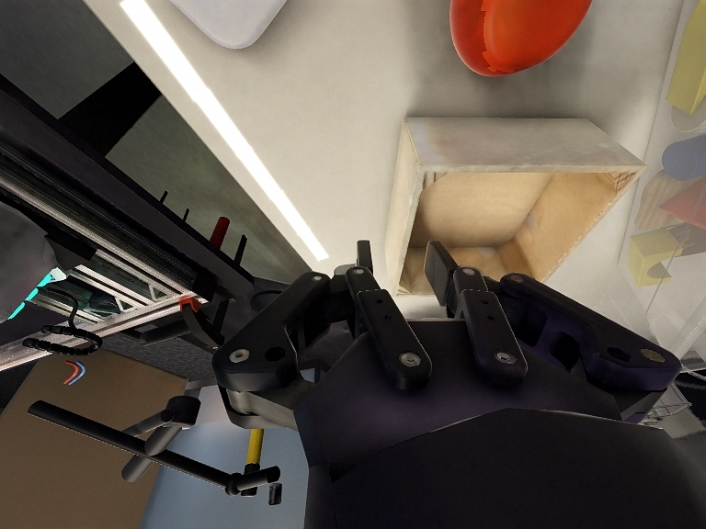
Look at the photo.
<question>Quick one: depth of the surface at (360, 206)? (Unit: cm) Leave out the unit.</question>
<answer>25.6</answer>
<question>How far away from the viewer does the surface at (460, 221) sit? (Unit: cm) Leave out the unit.</question>
<answer>26.6</answer>
<question>the camera and the surface at (298, 419) less than 5.1 cm apart?</question>
<answer>No</answer>
<question>Please compare the surface at (318, 410) and the surface at (100, 94) and say which is nearer to the camera.</question>
<answer>surface at (318, 410)</answer>
<question>Please report the distance between the lens and the surface at (511, 140). (Unit: cm) Leave out the unit.</question>
<answer>17.7</answer>
<question>Give the 3D distance separating the surface at (460, 221) and the surface at (318, 410). (Unit: cm) Leave out the unit.</question>
<answer>23.7</answer>
